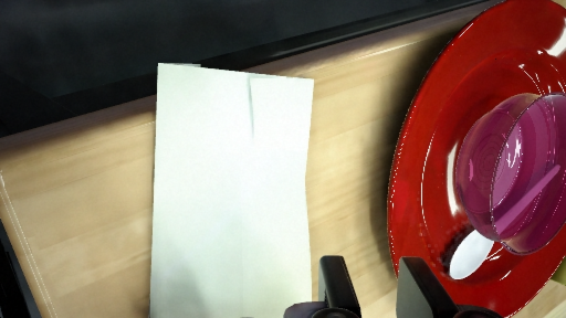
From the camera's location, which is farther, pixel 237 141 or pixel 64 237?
pixel 237 141

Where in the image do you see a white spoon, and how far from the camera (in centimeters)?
[465, 256], 40.9 centimeters

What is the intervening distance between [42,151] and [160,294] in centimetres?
9.4

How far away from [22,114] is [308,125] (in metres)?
0.193

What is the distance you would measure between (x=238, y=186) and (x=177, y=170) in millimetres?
35

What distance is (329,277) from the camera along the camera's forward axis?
0.469 feet

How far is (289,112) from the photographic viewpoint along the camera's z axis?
0.959 feet

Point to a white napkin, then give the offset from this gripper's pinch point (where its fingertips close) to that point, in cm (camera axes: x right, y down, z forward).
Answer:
[254,194], offset (-4.3, -2.0, 12.4)

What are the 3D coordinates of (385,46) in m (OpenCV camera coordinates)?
(0.065, -0.071, 0.330)

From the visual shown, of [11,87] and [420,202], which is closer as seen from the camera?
[420,202]

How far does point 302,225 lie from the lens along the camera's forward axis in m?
0.305

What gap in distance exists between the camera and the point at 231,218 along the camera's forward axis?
28.1cm

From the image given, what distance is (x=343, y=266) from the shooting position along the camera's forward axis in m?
0.150

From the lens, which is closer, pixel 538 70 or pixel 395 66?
pixel 395 66

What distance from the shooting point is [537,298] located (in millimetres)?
502

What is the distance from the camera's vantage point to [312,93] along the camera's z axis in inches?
11.93

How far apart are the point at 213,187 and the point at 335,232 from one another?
0.328ft

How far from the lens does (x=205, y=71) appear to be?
0.261 m

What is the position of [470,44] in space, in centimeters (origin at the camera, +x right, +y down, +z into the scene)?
(12.3, -7.5, 34.1)
